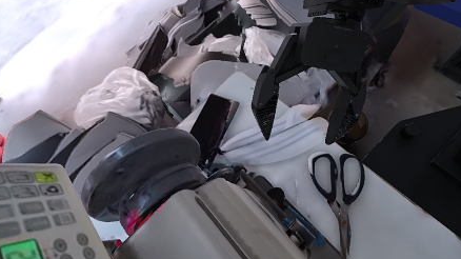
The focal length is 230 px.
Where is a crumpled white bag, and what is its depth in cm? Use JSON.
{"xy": [145, 100], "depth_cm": 79.0}
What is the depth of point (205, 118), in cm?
48.3
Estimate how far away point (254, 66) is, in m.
0.629
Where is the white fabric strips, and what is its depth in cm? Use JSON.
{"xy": [275, 147], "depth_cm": 42.9}
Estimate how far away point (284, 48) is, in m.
0.265
